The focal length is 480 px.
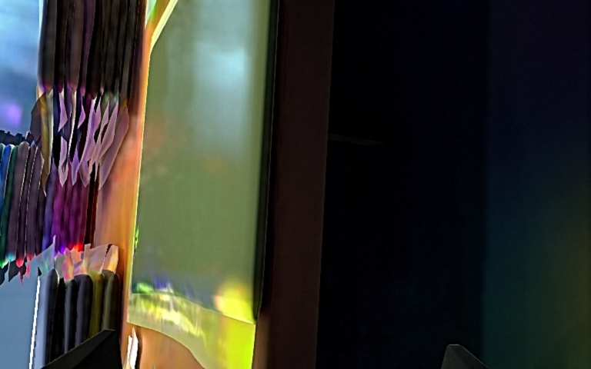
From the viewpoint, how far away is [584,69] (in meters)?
0.382

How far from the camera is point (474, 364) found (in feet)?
0.313

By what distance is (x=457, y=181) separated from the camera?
1.604 ft

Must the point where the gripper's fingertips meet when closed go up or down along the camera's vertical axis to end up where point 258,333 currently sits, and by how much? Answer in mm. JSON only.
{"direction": "down", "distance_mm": 31}

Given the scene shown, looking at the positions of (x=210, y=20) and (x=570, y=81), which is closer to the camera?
(x=210, y=20)

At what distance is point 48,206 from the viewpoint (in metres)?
0.951

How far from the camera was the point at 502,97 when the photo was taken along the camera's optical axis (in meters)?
0.450

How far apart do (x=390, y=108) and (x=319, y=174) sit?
1.251ft

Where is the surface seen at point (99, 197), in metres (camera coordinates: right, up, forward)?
(-0.378, -0.026, 0.936)

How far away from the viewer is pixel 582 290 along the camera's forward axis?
1.204ft

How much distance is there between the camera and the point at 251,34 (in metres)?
0.246

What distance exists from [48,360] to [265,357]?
0.471 metres

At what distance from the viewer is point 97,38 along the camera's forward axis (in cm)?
68.9

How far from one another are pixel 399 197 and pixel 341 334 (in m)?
0.210

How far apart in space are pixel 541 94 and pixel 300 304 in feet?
1.005

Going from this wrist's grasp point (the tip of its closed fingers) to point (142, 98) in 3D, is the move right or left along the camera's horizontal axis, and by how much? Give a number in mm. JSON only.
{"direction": "left", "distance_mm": 184}

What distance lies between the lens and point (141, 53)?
0.640 m

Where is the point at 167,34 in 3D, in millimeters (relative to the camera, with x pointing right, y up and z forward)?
(-117, 137, 442)

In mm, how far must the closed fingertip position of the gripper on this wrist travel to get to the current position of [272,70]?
155

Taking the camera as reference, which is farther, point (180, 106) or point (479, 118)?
point (479, 118)

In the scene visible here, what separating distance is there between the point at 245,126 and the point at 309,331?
0.105 metres

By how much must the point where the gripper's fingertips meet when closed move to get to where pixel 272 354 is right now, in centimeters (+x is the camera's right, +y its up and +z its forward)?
(-0.7, -3.9, 11.4)

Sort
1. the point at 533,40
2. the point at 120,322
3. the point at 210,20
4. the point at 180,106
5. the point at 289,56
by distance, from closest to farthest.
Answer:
the point at 289,56 < the point at 210,20 < the point at 180,106 < the point at 533,40 < the point at 120,322

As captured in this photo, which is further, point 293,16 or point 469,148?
point 469,148

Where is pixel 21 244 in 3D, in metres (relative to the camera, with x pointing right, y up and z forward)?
(-0.524, -0.114, 0.927)

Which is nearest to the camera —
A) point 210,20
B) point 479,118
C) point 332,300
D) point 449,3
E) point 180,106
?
point 210,20

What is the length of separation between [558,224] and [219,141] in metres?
0.284
